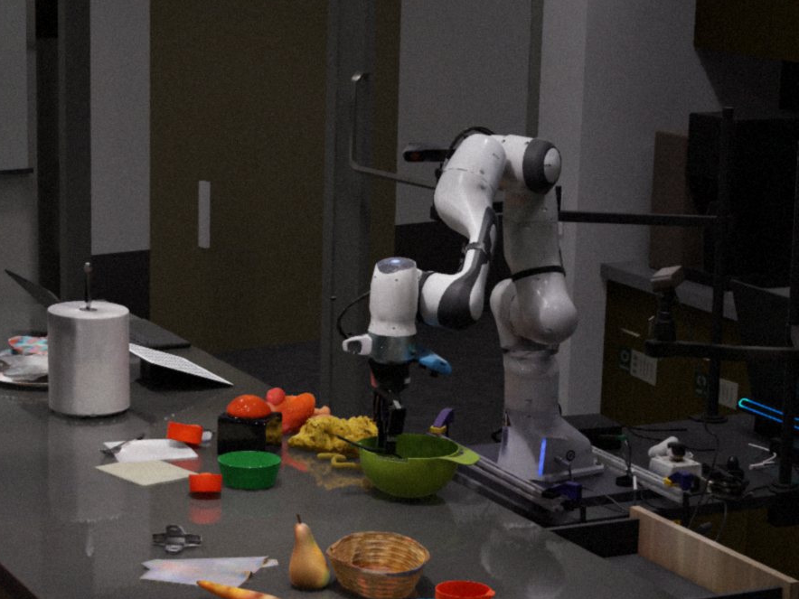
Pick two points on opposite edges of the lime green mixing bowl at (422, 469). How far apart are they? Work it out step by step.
True span ≈ 20.5 cm
Edges: (365, 475), (473, 452)
Apparent span = √((473 - 365)² + (475 - 452)²) = 110 px
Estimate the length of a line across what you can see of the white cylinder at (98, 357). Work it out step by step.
True span ≈ 16.9 cm
Edges: (47, 358), (129, 357)
Apparent span = √((129 - 47)² + (358 - 357)²) = 82 px
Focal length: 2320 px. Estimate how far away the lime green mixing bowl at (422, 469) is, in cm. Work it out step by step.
Distance from the camera = focal length · true span / apparent span = 2320 · 20.5 / 110 = 432.4 cm
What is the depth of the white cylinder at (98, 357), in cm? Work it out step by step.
Distance from the camera = focal length · true span / apparent span = 2320 · 16.9 / 82 = 478.1 cm
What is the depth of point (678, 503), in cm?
464.3
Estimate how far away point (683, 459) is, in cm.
474.1
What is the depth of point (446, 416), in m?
5.00
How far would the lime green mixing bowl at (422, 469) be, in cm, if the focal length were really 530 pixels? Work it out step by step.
Distance from the camera = focal length · true span / apparent span = 530 · 20.5 / 110 = 98.8 cm
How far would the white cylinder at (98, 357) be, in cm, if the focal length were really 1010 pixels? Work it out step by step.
Distance from the camera = focal length · true span / apparent span = 1010 · 16.9 / 82 = 208.2 cm
